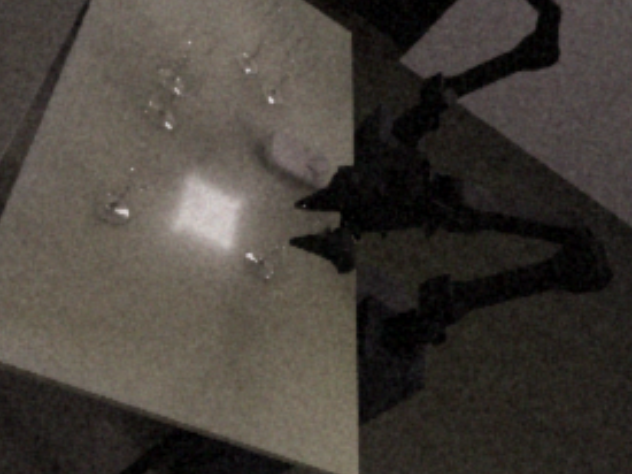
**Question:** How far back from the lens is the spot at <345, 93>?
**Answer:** Approximately 173.9 centimeters.

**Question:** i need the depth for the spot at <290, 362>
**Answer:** Approximately 116.3 centimeters.

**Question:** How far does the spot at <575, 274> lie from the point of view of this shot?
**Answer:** Approximately 114.8 centimeters.

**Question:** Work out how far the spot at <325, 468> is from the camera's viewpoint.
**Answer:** Approximately 108.6 centimeters.

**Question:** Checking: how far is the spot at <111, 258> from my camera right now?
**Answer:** Approximately 106.5 centimeters.

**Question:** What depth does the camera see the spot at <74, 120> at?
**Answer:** Approximately 117.1 centimeters.

